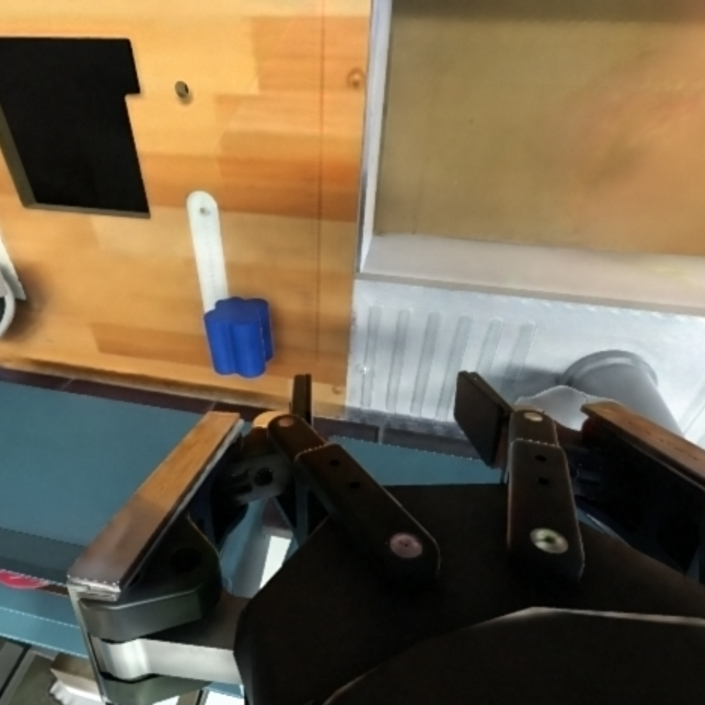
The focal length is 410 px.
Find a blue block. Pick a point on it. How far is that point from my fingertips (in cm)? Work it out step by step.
Where the fingertips would meet: pixel (383, 388), depth ~ 17.3 cm
Blue block: pixel (243, 335), depth ~ 24.6 cm
Forward = object depth - fingertip depth = 24.6 - 17.3 = 7.3 cm
Right of the fingertips ~ -7.2 cm
Down from the fingertips ~ -2.6 cm
Total distance = sqrt(forward**2 + right**2 + down**2) = sqrt(7.3**2 + (-7.2)**2 + (-2.6)**2) = 10.6 cm
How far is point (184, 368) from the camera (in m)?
0.321
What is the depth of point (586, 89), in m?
0.244
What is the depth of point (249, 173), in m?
0.227
